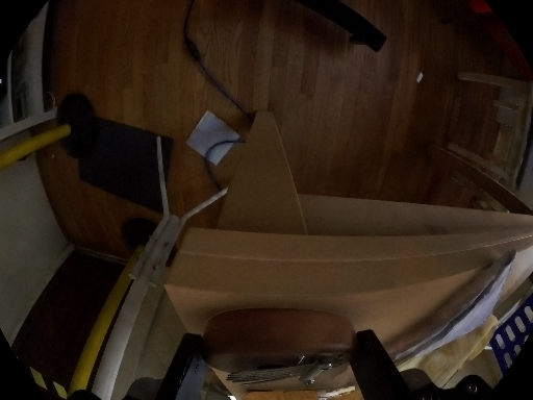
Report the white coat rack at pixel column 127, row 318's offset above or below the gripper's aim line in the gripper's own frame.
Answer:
202 mm down
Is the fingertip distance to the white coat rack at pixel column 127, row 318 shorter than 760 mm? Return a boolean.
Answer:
true
